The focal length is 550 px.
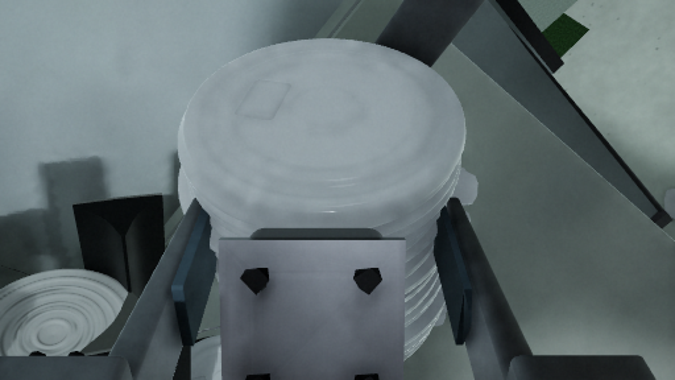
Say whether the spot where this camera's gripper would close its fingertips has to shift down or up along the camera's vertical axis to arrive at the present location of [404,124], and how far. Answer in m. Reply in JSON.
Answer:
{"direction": "up", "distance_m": 0.033}

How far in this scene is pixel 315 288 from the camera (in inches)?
3.16

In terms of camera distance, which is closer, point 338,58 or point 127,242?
point 338,58

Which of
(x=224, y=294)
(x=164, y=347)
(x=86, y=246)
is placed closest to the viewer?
(x=224, y=294)

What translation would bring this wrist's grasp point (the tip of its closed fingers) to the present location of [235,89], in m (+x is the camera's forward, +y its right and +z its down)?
(0.004, -0.031, -0.046)

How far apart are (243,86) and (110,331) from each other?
0.148m

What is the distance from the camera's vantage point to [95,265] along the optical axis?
0.349m

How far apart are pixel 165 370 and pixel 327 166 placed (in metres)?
0.069

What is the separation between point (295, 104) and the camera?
18.2 centimetres

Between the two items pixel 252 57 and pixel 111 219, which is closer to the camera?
pixel 252 57

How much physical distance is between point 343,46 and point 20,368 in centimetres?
14.9

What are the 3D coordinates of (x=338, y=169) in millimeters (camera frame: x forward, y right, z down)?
(160, 0, -6)

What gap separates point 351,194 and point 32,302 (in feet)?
0.845

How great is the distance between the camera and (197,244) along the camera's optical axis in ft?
0.514

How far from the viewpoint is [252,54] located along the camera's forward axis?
0.204 metres

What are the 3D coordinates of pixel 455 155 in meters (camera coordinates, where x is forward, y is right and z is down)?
(0.166, 0.035, -0.011)

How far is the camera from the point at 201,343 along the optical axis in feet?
1.428

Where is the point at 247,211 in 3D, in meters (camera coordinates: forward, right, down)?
(0.155, -0.025, 0.006)

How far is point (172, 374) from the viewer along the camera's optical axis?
14.2 cm

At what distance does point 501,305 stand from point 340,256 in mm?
70

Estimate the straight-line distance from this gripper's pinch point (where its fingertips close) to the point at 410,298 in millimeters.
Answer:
44

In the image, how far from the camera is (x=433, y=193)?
0.535ft

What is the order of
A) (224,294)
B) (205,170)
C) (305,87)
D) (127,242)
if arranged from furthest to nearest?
1. (127,242)
2. (305,87)
3. (205,170)
4. (224,294)

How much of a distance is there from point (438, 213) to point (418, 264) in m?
0.019

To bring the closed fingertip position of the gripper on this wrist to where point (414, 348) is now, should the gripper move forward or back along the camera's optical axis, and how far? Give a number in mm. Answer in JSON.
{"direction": "forward", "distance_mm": 45}

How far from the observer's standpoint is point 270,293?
0.080 metres

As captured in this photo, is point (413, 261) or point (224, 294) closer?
point (224, 294)
